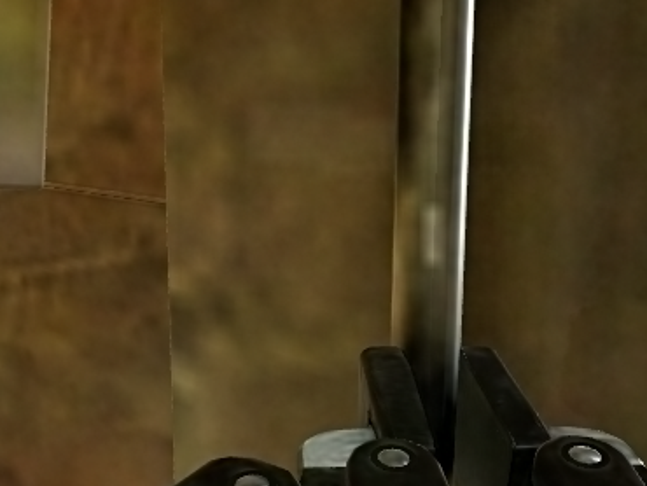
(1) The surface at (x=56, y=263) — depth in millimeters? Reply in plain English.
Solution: The surface at (x=56, y=263) has a depth from the camera of 548 mm.
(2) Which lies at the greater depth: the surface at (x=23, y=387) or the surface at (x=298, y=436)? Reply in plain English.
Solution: For the surface at (x=23, y=387) versus the surface at (x=298, y=436), the deeper object is the surface at (x=23, y=387).
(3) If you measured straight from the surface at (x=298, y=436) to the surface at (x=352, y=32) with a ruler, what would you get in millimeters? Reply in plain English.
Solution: In the real scene, the surface at (x=298, y=436) and the surface at (x=352, y=32) are separated by 94 mm, point to point.
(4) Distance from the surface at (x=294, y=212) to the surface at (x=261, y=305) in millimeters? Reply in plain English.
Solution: The surface at (x=294, y=212) lies at a distance from the surface at (x=261, y=305) of about 26 mm.
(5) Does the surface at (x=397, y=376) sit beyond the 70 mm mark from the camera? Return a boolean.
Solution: true
